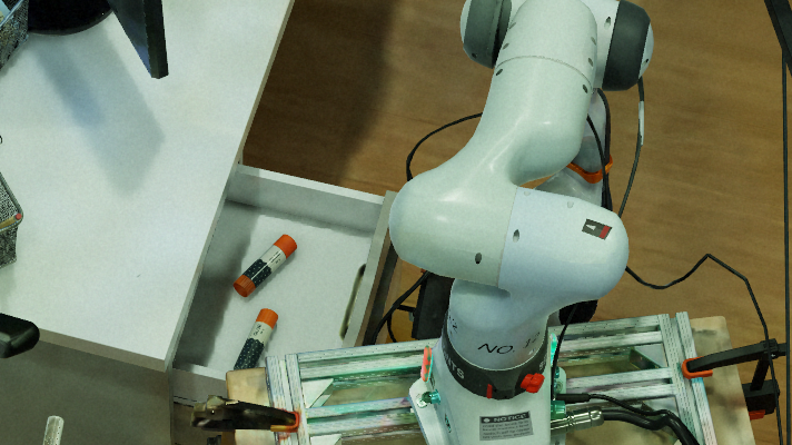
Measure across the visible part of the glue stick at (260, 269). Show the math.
Actual size ≈ 8.2 cm
Edges: (238, 293), (281, 249)
Size in pixels = √((281 - 238)² + (293 - 249)²) = 62 px
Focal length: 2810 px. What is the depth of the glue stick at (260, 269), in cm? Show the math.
Distance = focal length · actual size / size in pixels = 2810 · 8.2 / 62 = 371.6 cm
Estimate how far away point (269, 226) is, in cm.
379.8
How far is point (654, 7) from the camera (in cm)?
456.4
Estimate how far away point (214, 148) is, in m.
3.565
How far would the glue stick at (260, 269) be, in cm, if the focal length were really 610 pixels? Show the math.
Distance = focal length · actual size / size in pixels = 610 · 8.2 / 62 = 80.7 cm
